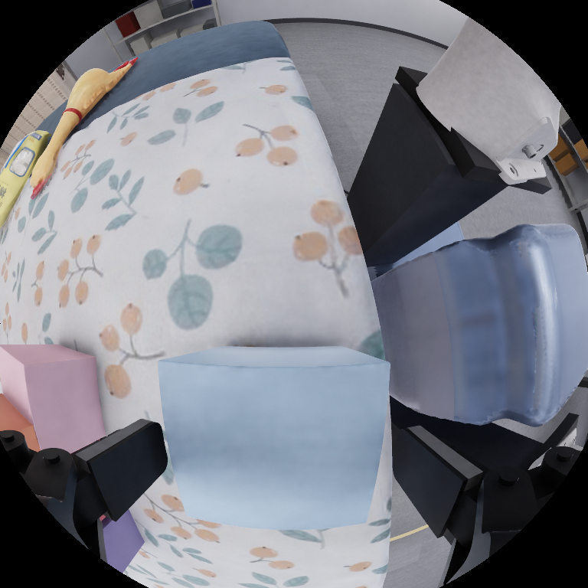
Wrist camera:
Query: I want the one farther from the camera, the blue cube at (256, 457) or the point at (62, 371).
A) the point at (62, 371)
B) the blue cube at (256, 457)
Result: A) the point at (62, 371)
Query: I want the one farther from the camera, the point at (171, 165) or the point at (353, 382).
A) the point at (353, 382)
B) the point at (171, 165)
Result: B) the point at (171, 165)
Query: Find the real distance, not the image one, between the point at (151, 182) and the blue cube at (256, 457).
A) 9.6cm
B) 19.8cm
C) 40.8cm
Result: B) 19.8cm
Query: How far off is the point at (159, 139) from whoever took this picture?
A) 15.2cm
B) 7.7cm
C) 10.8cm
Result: A) 15.2cm
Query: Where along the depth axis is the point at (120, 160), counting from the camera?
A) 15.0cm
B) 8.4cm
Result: A) 15.0cm
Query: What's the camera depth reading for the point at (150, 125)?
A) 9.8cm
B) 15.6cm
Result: B) 15.6cm
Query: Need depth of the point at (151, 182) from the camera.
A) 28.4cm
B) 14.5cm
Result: B) 14.5cm
